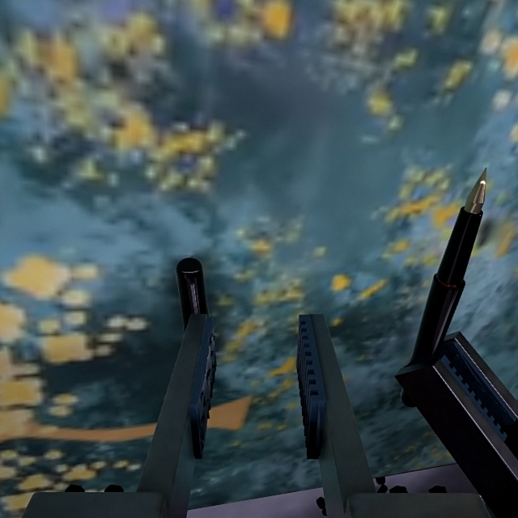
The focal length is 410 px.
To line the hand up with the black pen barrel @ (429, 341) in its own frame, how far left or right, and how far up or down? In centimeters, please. 7.2 cm right and 1.3 cm down
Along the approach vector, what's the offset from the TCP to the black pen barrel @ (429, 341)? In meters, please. 0.016 m
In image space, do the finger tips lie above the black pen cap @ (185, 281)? No
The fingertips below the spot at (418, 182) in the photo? Yes
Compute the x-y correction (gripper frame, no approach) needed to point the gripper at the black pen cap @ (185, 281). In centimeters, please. 2.7 cm left and 2.0 cm up
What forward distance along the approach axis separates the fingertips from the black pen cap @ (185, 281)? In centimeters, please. 1.0 cm
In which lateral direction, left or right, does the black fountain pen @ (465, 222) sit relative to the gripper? Right
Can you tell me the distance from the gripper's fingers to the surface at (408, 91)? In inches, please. 4.1 in
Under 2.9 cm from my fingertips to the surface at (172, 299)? No
